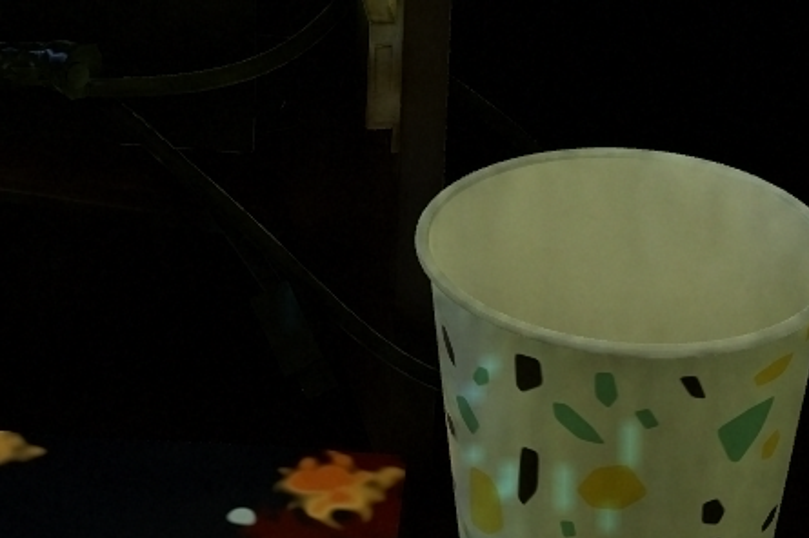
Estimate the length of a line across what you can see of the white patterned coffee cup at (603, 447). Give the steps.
Physical size ≈ 7.6 cm
Edges: (451, 469), (797, 420)
Size in the image = sqrt((797 - 451)^2 + (469 - 420)^2) = 349 px
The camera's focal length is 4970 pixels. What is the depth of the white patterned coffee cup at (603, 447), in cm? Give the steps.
Distance = focal length * physical size / size in the image = 4970 * 7.6 / 349 = 108.2 cm
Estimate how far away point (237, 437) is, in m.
1.188
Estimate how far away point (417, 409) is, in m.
1.151
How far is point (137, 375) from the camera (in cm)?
121.0
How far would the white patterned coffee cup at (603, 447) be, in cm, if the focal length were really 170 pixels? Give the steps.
Distance = focal length * physical size / size in the image = 170 * 7.6 / 349 = 3.7 cm
